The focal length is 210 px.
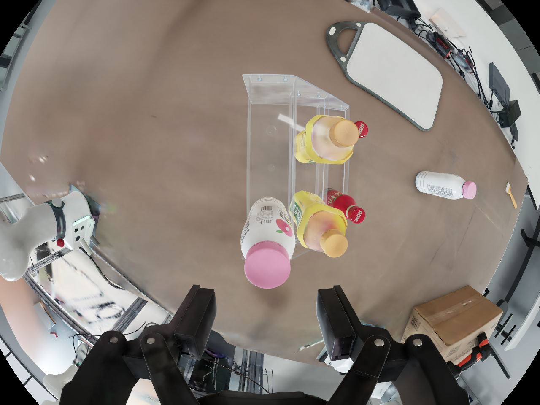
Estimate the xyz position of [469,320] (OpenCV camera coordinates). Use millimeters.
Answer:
(685, 406, 408)

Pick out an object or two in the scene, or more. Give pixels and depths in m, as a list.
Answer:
- barcode scanner (447,362): 0.368 m
- white bottle (454,182): 0.351 m
- white cutting board (405,86): 0.446 m

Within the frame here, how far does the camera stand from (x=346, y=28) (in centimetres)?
42.6

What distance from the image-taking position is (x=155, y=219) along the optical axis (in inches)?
20.61

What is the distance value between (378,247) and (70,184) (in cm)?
101.8

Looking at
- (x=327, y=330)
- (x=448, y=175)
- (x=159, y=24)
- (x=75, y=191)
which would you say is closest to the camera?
(x=327, y=330)

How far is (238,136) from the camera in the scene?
487 mm

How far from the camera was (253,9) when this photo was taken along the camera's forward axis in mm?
416

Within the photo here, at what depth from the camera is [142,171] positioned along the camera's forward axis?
500 mm

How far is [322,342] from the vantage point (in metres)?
0.606

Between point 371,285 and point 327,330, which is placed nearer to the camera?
point 327,330

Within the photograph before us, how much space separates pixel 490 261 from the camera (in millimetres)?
570

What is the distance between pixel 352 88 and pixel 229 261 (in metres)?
0.560

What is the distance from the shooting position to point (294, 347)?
609mm

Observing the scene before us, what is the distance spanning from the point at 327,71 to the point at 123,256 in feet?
2.626

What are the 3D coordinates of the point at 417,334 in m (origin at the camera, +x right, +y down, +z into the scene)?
(0.068, 0.061, 0.067)

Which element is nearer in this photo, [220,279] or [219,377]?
[220,279]

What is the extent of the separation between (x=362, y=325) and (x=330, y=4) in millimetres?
730
